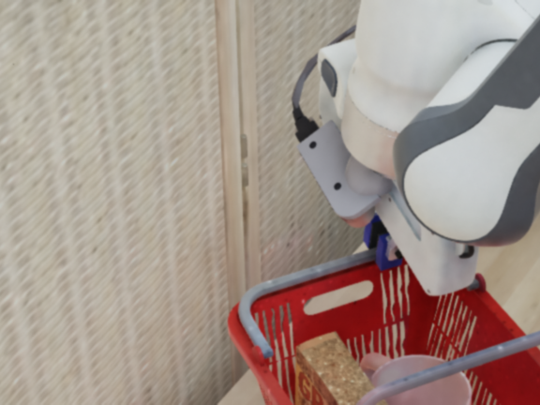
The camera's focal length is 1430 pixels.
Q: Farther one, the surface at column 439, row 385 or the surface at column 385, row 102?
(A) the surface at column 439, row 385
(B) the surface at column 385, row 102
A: A
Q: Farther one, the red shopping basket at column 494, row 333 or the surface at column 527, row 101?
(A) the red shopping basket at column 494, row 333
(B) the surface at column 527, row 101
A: A
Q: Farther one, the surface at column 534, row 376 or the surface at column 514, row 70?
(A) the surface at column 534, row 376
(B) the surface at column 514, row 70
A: A
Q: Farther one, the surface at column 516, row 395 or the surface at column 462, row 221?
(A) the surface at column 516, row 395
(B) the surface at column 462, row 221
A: A
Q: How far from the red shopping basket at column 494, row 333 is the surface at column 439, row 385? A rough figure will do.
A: 3 in
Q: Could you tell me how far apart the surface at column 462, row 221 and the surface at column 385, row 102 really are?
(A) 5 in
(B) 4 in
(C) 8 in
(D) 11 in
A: A
